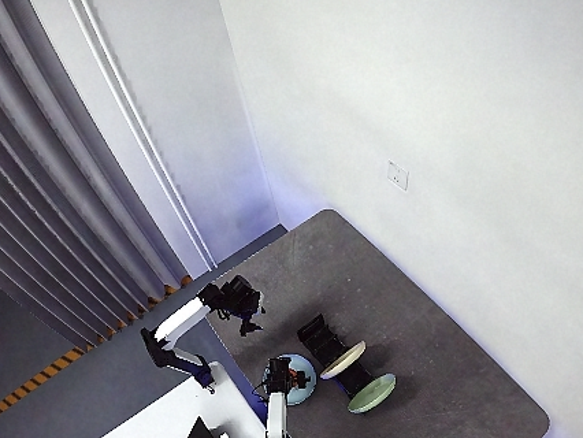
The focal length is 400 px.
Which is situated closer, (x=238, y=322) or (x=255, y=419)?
(x=255, y=419)

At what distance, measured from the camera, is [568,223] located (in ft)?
2.475

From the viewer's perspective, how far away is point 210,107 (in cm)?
196.3

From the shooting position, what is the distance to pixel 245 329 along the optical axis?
123.0cm

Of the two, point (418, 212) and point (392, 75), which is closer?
point (392, 75)

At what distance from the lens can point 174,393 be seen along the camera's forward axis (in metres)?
1.403

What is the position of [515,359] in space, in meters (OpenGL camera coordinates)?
(0.791, -0.473, -1.182)

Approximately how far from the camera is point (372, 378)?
4.163 feet

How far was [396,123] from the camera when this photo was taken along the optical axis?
1144 mm

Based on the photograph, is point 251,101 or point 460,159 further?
point 251,101

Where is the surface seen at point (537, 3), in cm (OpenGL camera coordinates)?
(43.9, 40.4, -55.7)

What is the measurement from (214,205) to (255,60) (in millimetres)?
979

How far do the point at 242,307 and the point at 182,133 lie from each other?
43.73 inches

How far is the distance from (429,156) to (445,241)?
0.313 metres

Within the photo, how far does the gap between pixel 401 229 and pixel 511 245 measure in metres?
0.520

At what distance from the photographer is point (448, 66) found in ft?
2.771

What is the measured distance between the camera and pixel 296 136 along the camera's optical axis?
1806 millimetres

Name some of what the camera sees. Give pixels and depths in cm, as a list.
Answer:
- black plate rack (323, 344): 138.0 cm
- green plate (367, 401): 122.6 cm
